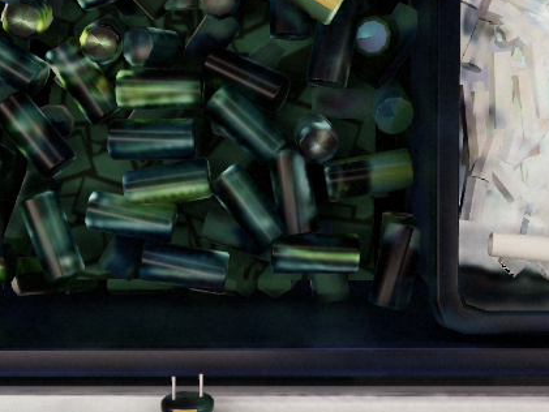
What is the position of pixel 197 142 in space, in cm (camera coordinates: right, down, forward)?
(-1.9, -1.6, 18.5)

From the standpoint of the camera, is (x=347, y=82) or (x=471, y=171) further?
(x=347, y=82)

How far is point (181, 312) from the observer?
6.78 inches

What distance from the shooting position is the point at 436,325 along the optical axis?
15.9 cm

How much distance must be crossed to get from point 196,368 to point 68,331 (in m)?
0.03

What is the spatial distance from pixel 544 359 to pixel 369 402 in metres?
0.04

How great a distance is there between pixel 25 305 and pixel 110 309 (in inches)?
0.86

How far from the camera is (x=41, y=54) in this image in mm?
214

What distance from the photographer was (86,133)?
185mm

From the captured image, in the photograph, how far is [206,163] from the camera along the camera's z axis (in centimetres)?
17.3

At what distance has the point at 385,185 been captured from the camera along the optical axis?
17.7 centimetres

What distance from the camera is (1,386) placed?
143 mm

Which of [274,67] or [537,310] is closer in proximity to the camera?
[537,310]

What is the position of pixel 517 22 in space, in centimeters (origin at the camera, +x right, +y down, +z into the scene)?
(4.8, -3.6, 14.8)

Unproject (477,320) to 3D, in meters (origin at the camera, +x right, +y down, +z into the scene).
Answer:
(0.039, 0.022, 0.142)

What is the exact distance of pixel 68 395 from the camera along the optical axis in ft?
0.45

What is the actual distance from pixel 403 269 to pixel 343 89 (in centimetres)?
4.6

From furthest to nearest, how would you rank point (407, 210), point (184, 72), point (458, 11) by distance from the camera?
point (407, 210), point (184, 72), point (458, 11)

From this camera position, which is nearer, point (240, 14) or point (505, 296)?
point (505, 296)

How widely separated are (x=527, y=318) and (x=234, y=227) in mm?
72

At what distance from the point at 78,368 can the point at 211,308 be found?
4.3 centimetres

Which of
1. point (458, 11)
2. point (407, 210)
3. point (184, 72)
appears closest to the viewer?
point (458, 11)

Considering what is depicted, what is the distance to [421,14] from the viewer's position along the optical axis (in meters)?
0.17
